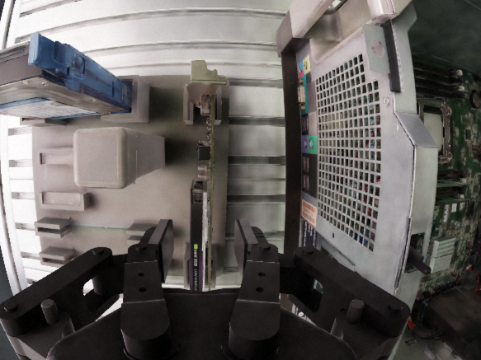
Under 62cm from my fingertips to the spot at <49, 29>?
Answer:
Yes.
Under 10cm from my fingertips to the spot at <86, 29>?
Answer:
No.
